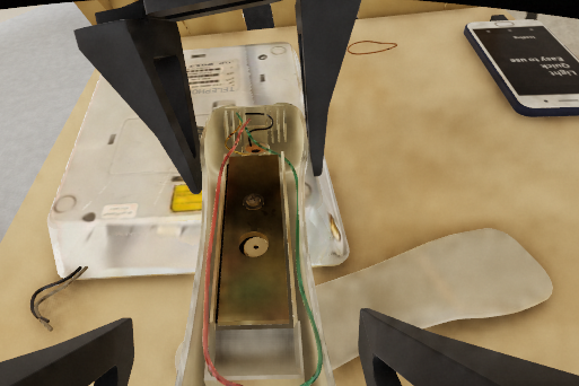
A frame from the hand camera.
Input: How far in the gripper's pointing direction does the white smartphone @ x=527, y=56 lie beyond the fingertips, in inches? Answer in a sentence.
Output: In the gripper's forward direction, the gap from the tips to the white smartphone @ x=527, y=56 measures 10.3 in.
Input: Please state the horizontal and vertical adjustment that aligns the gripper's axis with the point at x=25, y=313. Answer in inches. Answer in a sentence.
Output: The alignment correction needed for the point at x=25, y=313 in gripper coordinates is 5.1 in left and 2.1 in down.
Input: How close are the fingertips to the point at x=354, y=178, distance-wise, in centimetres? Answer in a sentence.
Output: The Euclidean distance from the gripper fingertips to the point at x=354, y=178 is 18.3 cm.
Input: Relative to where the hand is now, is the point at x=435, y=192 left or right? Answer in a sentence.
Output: Horizontally, the point at x=435, y=192 is offset from the gripper to the right.
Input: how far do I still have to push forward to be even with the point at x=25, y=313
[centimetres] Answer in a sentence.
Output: The along-axis distance from the fingertips to the point at x=25, y=313 works out to 10.1 cm.
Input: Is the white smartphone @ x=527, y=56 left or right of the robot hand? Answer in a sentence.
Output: The lateral correction needed for the white smartphone @ x=527, y=56 is to the right.
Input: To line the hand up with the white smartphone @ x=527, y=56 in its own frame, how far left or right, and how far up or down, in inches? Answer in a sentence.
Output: Aligning the claw with the white smartphone @ x=527, y=56 in the gripper's own frame takes 9.7 in right and 3.9 in up.
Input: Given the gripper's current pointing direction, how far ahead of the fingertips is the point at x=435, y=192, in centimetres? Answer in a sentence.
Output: The gripper's remaining advance to be level with the point at x=435, y=192 is 15.2 cm.
